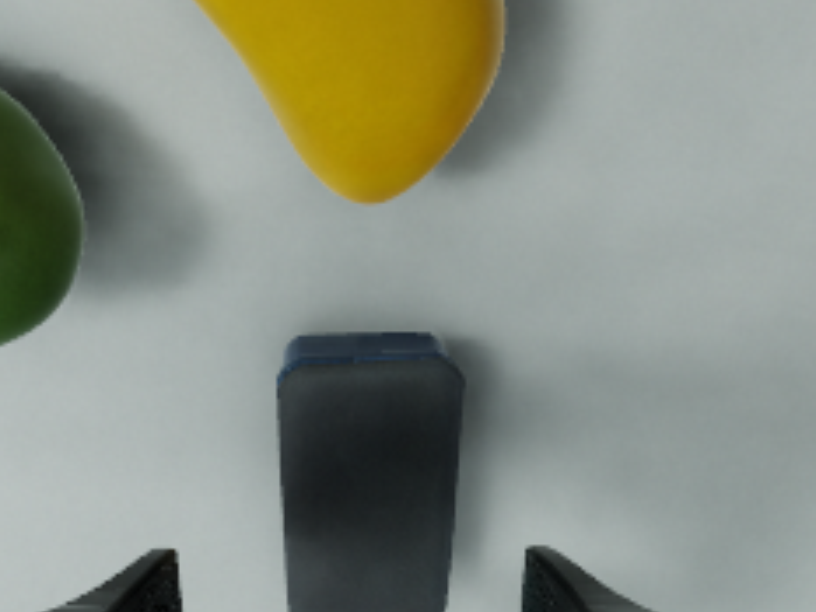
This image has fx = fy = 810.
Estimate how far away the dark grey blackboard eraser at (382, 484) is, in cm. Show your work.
Physical size ≈ 5.4 cm
Edges: (281, 484), (457, 484)
Apparent size = 457 - 281 = 176 px
Depth = focal length · physical size / apparent size = 810 · 5.4 / 176 = 24.9 cm
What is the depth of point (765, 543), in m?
0.297
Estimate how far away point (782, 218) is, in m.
0.229
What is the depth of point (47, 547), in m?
0.299
